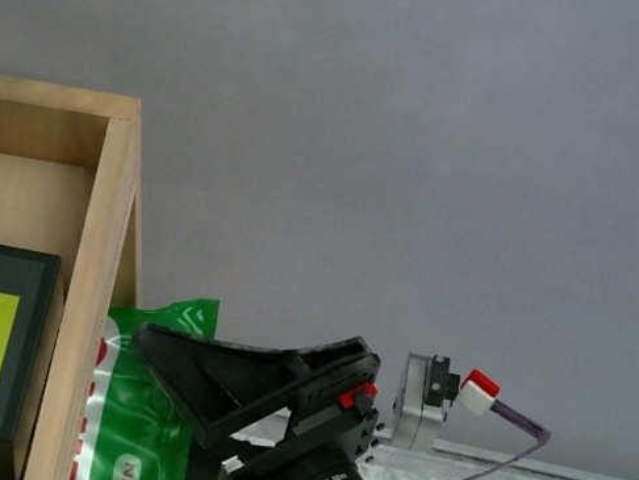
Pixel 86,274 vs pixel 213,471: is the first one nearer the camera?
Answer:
Yes
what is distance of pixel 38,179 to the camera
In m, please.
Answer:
1.46 m
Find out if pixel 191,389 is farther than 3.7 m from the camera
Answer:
No
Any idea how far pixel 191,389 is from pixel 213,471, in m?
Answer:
0.10 m
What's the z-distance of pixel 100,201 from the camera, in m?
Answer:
1.40 m
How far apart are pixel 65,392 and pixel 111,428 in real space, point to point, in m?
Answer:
0.20 m
